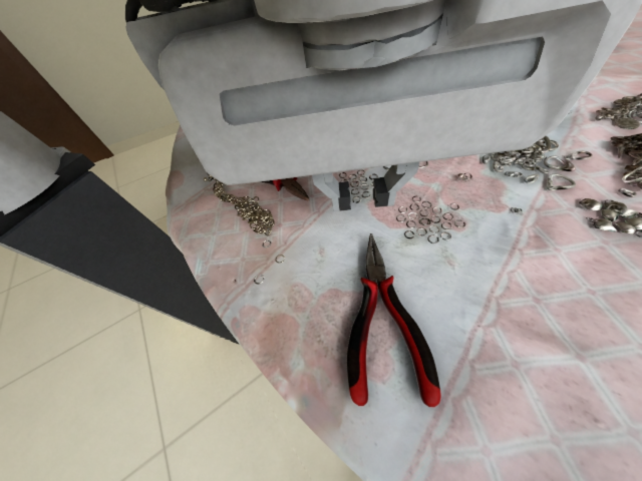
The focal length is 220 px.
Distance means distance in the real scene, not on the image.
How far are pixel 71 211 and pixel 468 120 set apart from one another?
51.1 centimetres

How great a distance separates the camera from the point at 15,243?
29.3cm

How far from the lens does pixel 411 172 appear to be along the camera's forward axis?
0.488 ft

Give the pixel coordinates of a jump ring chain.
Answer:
(261, 214)

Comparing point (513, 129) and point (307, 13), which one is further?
point (513, 129)

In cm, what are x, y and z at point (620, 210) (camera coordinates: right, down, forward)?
(23.9, -2.4, 17.6)

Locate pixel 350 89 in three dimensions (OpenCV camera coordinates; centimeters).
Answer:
(1.4, -7.1, 10.4)

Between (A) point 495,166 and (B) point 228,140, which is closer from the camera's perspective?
(B) point 228,140

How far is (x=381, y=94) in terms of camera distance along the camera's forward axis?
105mm

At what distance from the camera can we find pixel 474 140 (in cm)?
12.2

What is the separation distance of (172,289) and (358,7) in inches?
24.30

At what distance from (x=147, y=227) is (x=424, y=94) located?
1.739 feet

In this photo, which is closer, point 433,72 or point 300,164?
point 433,72

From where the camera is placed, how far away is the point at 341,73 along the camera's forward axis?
0.10 m

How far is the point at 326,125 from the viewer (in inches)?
4.52

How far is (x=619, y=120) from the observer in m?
0.24

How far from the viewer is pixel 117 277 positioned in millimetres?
414
